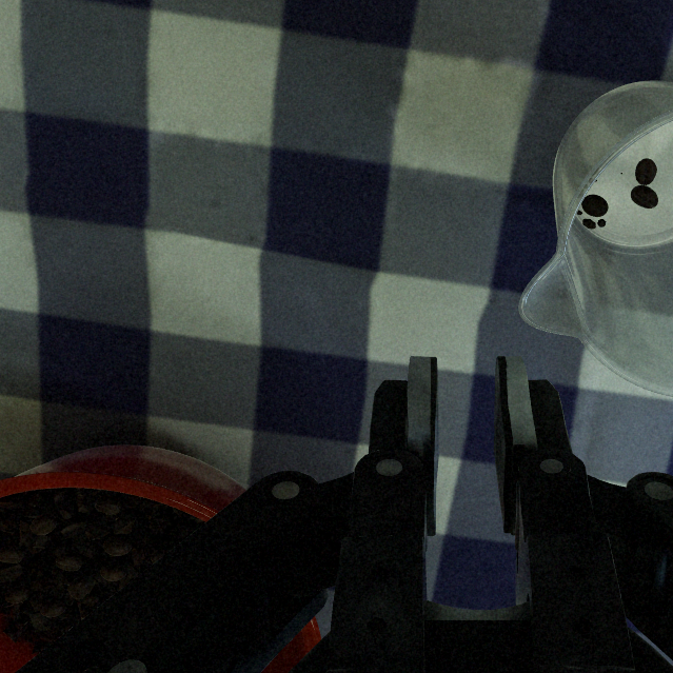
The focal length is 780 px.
(1) Tell me how far into the scene the spot at (458, 508) sits, measured from the camera. [cm] Tell me briefly.
Solution: The depth at the spot at (458, 508) is 34 centimetres.
(2) Calculate the distance from the spot at (509, 472) to the spot at (17, 242). [cm] Answer in a sentence.
Solution: In the real scene, the spot at (509, 472) and the spot at (17, 242) are separated by 23 centimetres, point to point.
(3) How far from the camera would you say the spot at (509, 472) is, in cm? Tell me briefly.
Solution: The depth of the spot at (509, 472) is 15 centimetres.
(4) What's the depth to the spot at (480, 417), in cm? Answer in a sentence.
Solution: The spot at (480, 417) appears at a camera distance of 32 centimetres.
(5) Measure how far the spot at (379, 370) and the spot at (332, 204) are from each other. [cm] Answer in a sentence.
Solution: The spot at (379, 370) and the spot at (332, 204) are 7 centimetres apart.
